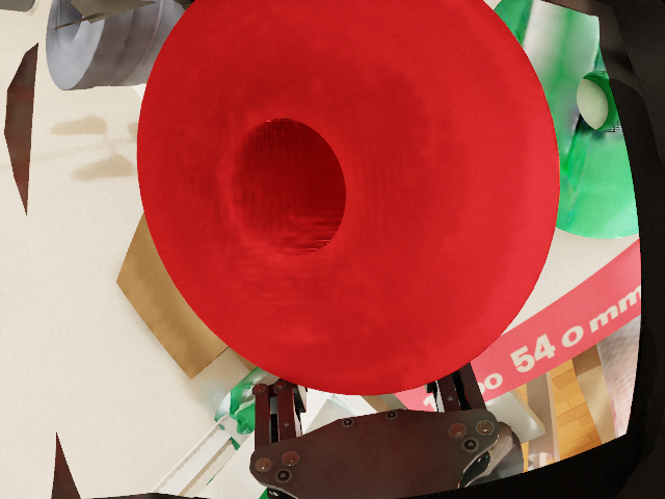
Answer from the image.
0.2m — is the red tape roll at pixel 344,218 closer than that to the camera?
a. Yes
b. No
a. Yes
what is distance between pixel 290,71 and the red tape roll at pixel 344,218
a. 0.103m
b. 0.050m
b. 0.050m
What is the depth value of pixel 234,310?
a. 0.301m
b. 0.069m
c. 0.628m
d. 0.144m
d. 0.144m
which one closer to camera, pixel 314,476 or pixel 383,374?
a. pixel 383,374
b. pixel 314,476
b. pixel 314,476
